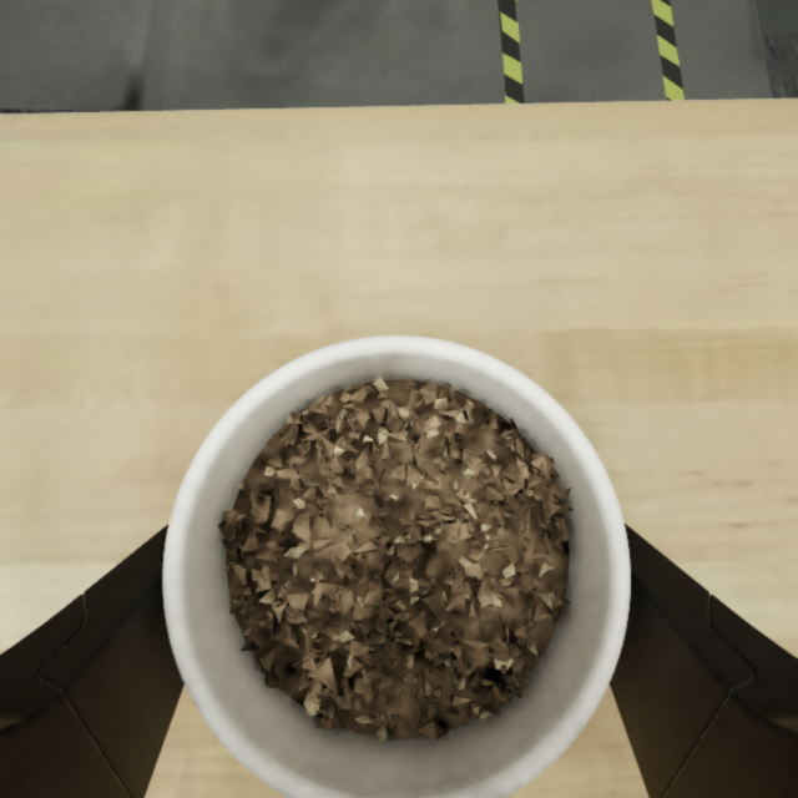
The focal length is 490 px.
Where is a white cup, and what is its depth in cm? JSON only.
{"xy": [478, 620], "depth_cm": 9.7}
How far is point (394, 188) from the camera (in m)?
0.18
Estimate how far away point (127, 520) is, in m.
0.16
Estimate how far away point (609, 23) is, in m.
1.38
